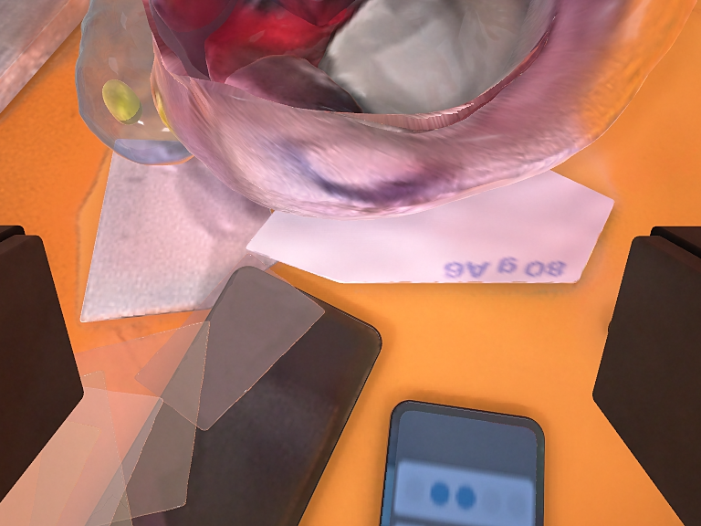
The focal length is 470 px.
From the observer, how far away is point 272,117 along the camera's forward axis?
0.153m

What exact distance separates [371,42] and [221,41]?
6.1 cm

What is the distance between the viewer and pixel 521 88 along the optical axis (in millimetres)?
169

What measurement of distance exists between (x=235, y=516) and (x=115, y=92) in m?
0.179

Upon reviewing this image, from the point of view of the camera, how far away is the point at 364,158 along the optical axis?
0.543 feet

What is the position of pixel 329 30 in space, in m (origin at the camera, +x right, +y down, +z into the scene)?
(-0.009, -0.096, 0.192)

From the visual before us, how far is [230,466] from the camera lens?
7.70 inches

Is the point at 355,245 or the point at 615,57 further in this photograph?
the point at 355,245

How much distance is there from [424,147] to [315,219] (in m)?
0.082

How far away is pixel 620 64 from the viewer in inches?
6.47

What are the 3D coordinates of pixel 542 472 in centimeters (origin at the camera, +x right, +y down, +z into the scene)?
(8.2, 8.9, 20.1)

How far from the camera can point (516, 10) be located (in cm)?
19.5

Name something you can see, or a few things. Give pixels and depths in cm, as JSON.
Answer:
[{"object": "clear plastic sheets", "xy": [131, 431], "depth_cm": 19.2}]

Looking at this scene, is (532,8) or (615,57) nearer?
(615,57)

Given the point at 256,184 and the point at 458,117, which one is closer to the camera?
the point at 458,117

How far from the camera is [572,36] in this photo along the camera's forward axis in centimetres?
16.6

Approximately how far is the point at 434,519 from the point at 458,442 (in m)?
0.032

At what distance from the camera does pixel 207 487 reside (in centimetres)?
19.3
